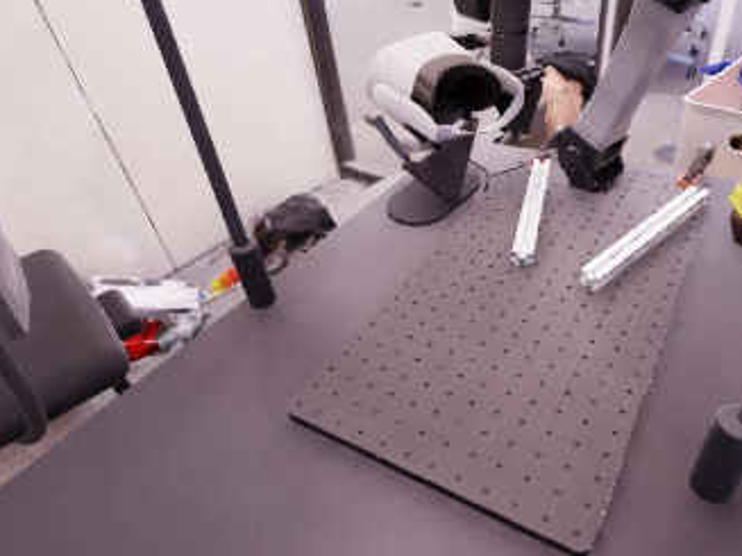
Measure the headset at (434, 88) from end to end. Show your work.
Real span ~ 18.4 cm
Edge pixels: (377, 54), (501, 128)
Span in the image = sqrt((501 - 377)**2 + (128 - 54)**2) = 144 px
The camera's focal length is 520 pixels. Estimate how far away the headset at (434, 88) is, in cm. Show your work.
Distance from the camera = focal length * real span / span in the image = 520 * 18.4 / 144 = 66.4 cm
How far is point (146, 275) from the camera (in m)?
2.068
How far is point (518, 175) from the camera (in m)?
0.833
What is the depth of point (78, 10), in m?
1.620
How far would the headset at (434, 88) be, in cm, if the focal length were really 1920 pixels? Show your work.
Distance from the camera = focal length * real span / span in the image = 1920 * 18.4 / 144 = 245.3 cm
